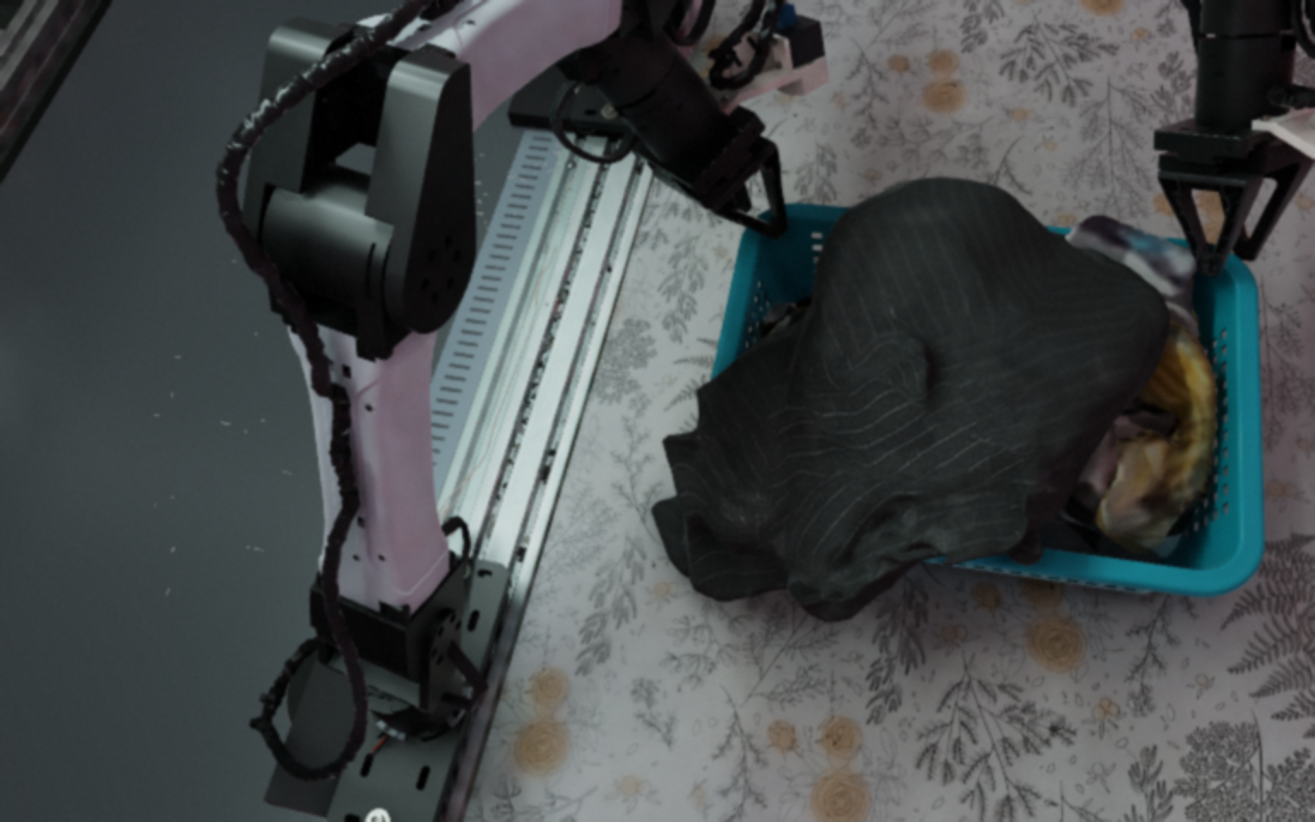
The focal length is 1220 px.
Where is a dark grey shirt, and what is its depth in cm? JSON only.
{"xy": [937, 314], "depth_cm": 75.5}
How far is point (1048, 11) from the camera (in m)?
1.099
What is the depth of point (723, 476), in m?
0.781
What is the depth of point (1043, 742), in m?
0.794
